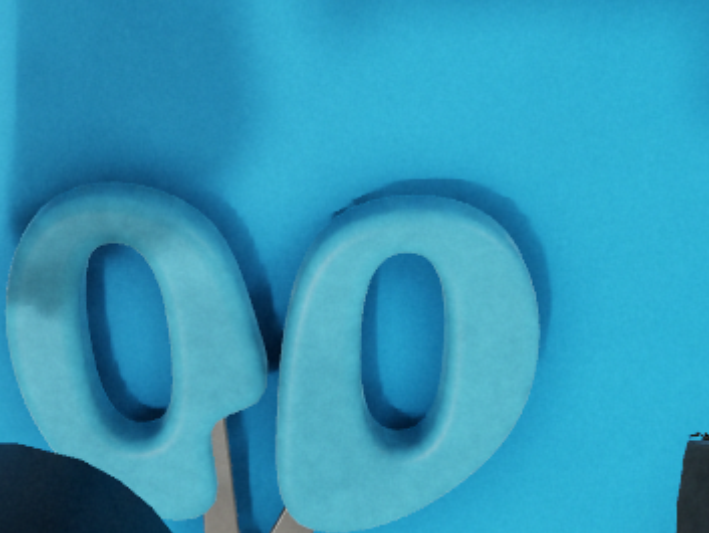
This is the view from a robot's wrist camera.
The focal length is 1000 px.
lens-to-pixel (372, 248) distance ... 13 cm
larger camera distance pixel (302, 332) or pixel (262, 513) ... pixel (262, 513)
lens-to-blue scissors at (215, 352) distance ... 14 cm
sensor-to-pixel (95, 312) distance ... 14 cm
pixel (418, 244) depth estimate ... 13 cm
